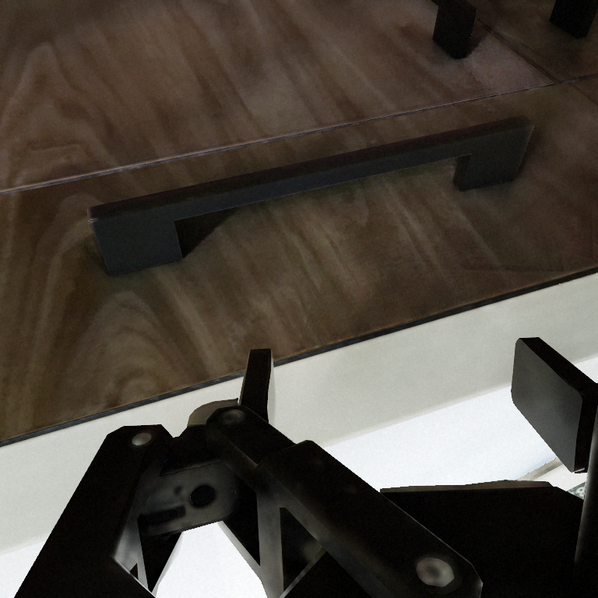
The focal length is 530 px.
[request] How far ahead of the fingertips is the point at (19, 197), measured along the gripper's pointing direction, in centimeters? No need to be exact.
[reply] I'd say 14 cm.
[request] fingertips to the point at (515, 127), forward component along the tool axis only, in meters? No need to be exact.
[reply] The point at (515, 127): 0.12 m.
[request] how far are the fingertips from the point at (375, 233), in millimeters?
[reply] About 107 mm.
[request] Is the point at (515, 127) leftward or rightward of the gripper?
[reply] The point at (515, 127)? right.
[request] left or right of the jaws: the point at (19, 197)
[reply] Left, I think.
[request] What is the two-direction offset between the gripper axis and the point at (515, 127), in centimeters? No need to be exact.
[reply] Move 8 cm right and 7 cm up.
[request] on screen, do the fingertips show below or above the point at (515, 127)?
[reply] In the image, the fingertips are below the point at (515, 127).
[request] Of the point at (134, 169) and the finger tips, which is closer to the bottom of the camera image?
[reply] The finger tips are closer to the bottom edge than the point at (134, 169).
